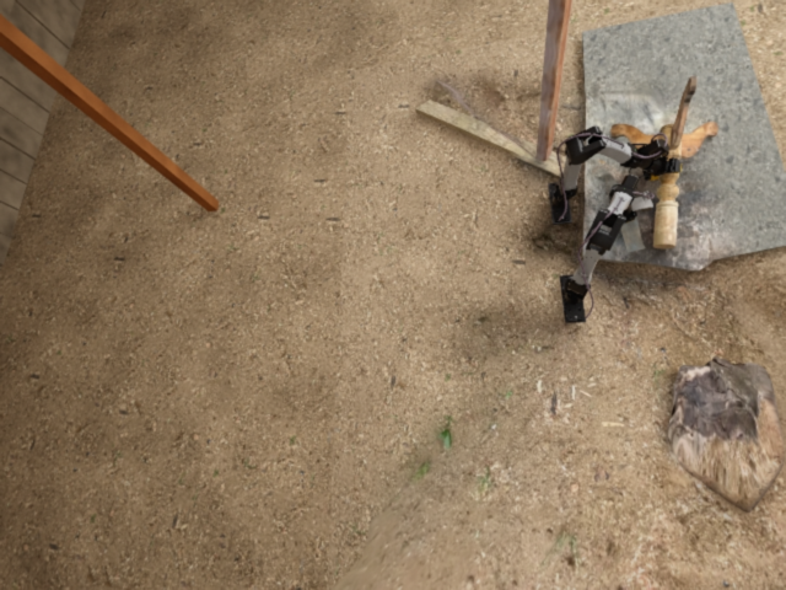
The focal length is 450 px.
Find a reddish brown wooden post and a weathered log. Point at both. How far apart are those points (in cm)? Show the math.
Reddish brown wooden post: at (553, 84), depth ≈ 167.8 cm
Weathered log: at (733, 432), depth ≈ 155.4 cm
Difference across the image ≈ 139.3 cm
Depth difference = 167.8 - 155.4 = 12.4 cm
Total distance = √(difference across the image² + depth difference²) = √(139.3² + 12.4²) = 139.9 cm
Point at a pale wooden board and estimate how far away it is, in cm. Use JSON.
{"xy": [452, 117], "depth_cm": 232.5}
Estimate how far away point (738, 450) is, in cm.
154.1
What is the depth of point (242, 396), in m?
2.156
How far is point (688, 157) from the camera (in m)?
1.963
